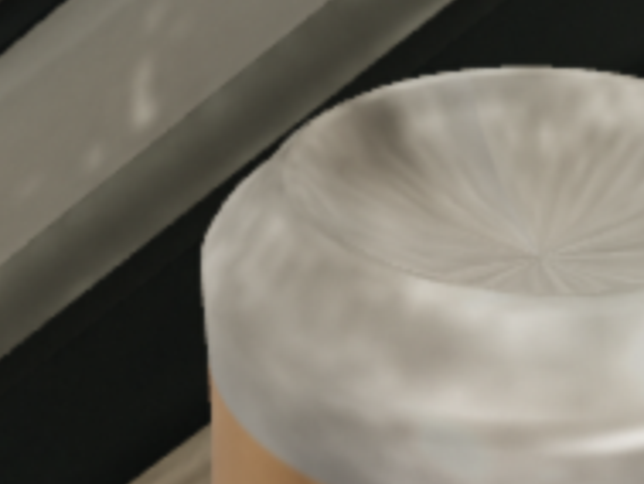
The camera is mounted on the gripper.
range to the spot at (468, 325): 5.0 inches
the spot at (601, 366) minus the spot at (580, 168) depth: -1.4 inches
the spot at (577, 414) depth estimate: 4.9 inches
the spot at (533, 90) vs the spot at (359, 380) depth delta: 1.4 inches
